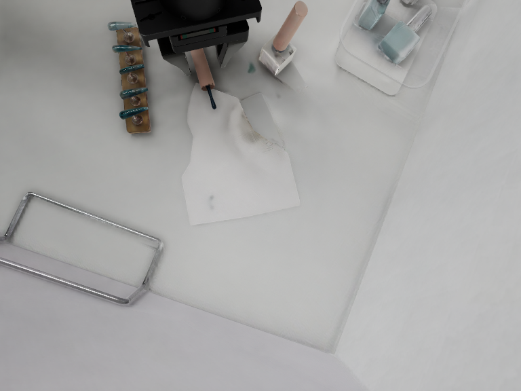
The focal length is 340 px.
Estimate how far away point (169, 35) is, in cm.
26.9
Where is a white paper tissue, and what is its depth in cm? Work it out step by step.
Position in the image: (231, 156)
Edge pixels: (223, 92), (245, 217)
Size in pixels = √((245 − 223)² + (217 − 92)²) = 127 px
Physical size ≈ 14.2 cm
Distance from the camera = focal length × physical size ÷ size in pixels = 340 × 14.2 ÷ 127 = 38.0 cm
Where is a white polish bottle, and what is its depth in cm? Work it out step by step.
Position in the image: (276, 63)
Edge pixels: (266, 43), (287, 64)
Size in pixels = √((287 − 266)² + (64 − 43)²) = 30 px
Physical size ≈ 3.3 cm
Distance from the camera = focal length × physical size ÷ size in pixels = 340 × 3.3 ÷ 30 = 37.4 cm
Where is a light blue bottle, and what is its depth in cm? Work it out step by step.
Position in the image: (399, 50)
Edge pixels: (388, 33), (409, 52)
Size in pixels = √((409 − 388)² + (52 − 33)²) = 28 px
Physical size ≈ 3.3 cm
Distance from the camera = focal length × physical size ÷ size in pixels = 340 × 3.3 ÷ 28 = 40.1 cm
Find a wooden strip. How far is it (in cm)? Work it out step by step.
Position in the image: (138, 115)
Edge pixels: (122, 21), (137, 133)
Size in pixels = √((137 − 122)² + (133 − 21)²) = 113 px
Physical size ≈ 11.0 cm
Distance from the camera = focal length × physical size ÷ size in pixels = 340 × 11.0 ÷ 113 = 33.1 cm
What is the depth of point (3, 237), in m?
0.33
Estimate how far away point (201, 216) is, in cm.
36.4
